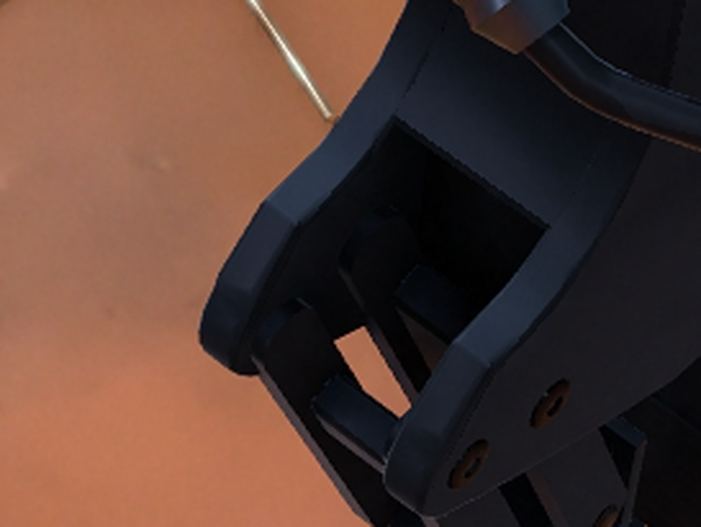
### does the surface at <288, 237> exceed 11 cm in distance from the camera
yes

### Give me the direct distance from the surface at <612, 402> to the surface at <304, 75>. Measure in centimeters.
20.8

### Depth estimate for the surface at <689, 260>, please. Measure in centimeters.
27.7

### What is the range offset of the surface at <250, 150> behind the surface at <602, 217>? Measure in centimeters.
21.9

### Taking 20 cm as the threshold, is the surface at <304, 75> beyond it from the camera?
yes

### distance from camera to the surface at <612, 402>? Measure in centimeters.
28.2

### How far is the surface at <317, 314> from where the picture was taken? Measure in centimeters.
27.2

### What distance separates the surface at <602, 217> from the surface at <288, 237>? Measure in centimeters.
2.4

